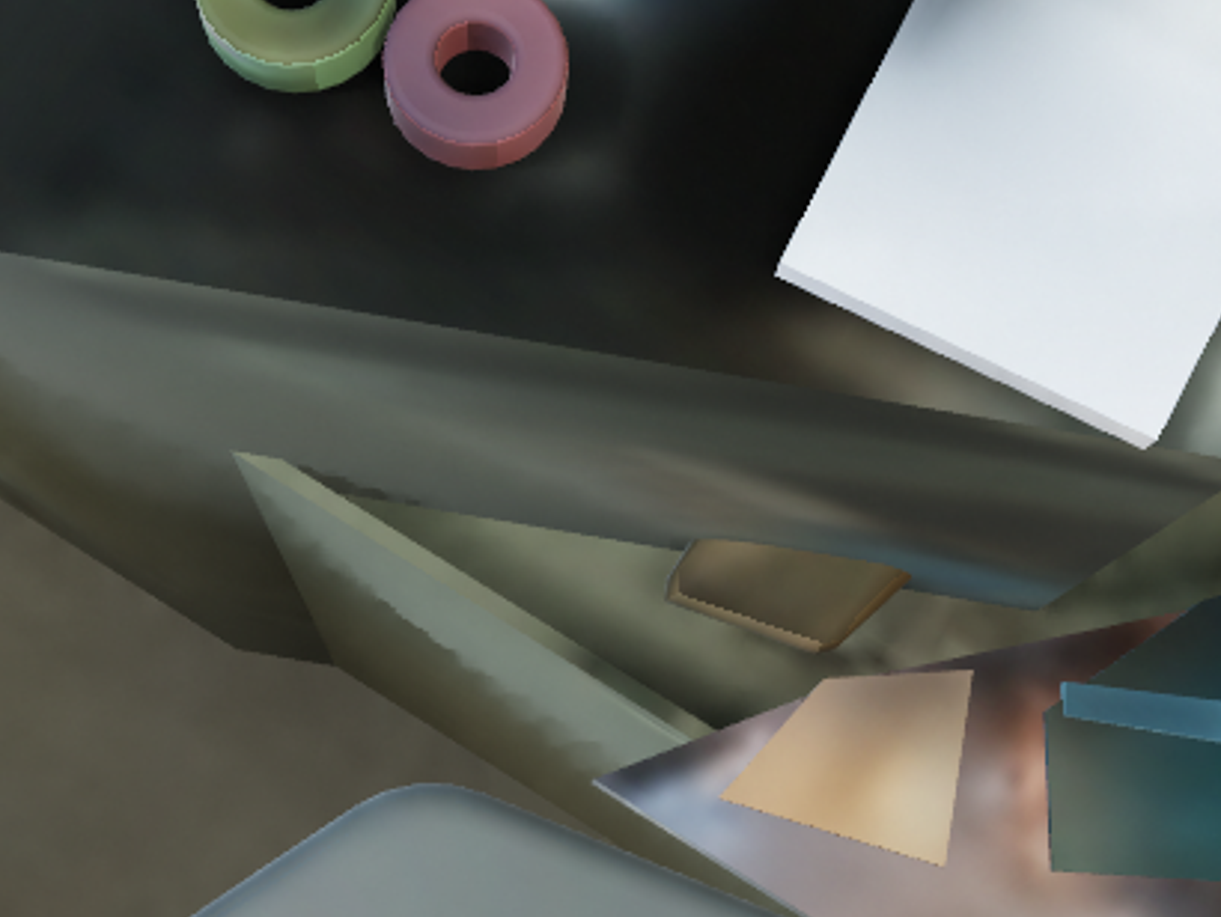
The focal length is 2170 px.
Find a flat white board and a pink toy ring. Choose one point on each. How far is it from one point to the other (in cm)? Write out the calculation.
Flat white board: at (981, 165), depth ≈ 41.1 cm
Pink toy ring: at (489, 16), depth ≈ 40.8 cm
Offset across the image ≈ 9.7 cm
Depth offset = 41.1 - 40.8 = 0.3 cm
Straight-line distance = √(offset across the image² + depth offset²) = √(9.7² + 0.3²) = 9.7 cm
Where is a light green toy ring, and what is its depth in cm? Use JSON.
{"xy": [326, 43], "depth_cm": 40.5}
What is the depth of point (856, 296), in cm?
40.4
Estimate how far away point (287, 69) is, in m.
0.41
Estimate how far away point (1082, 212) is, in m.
0.41
